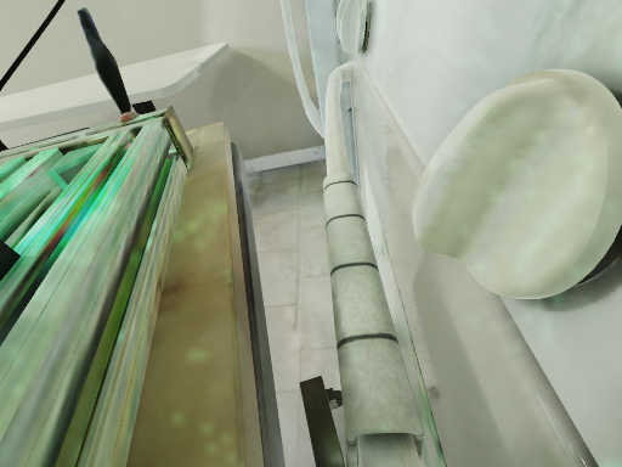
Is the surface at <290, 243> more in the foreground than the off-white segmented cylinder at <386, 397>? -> no
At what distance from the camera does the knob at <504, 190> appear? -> 2.5 inches
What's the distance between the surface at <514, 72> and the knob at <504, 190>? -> 1.8 inches
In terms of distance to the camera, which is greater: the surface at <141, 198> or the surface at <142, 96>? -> the surface at <142, 96>
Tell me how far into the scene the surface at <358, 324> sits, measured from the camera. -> 4.7 inches
